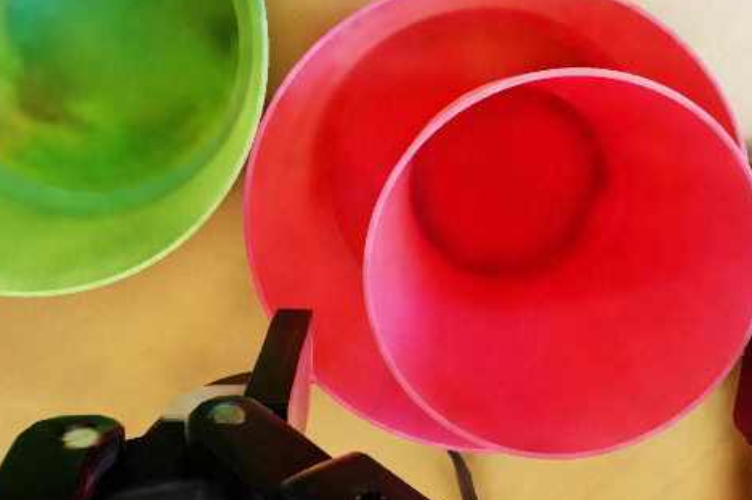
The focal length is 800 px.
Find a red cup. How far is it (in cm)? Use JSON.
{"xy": [539, 340], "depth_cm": 19.7}
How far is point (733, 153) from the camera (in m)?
0.14
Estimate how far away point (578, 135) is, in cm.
22.4
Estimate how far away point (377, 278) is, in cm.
16.3
